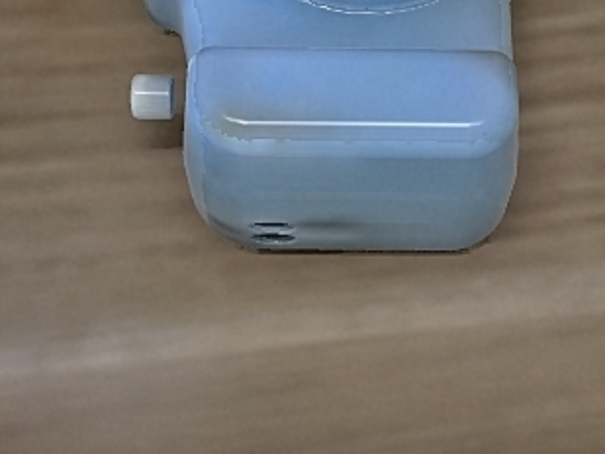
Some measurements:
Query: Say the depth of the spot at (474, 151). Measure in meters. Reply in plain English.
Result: From where the picture was taken, the spot at (474, 151) is about 0.149 m away.
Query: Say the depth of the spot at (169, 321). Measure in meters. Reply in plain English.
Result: From where the picture was taken, the spot at (169, 321) is about 0.172 m away.
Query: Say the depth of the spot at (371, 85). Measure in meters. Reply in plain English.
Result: From where the picture was taken, the spot at (371, 85) is about 0.150 m away.
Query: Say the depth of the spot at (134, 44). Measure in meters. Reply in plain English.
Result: From where the picture was taken, the spot at (134, 44) is about 0.189 m away.
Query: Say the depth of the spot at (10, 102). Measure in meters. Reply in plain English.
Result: From where the picture was taken, the spot at (10, 102) is about 0.185 m away.
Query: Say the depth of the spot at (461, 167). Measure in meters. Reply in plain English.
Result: From where the picture was taken, the spot at (461, 167) is about 0.152 m away.
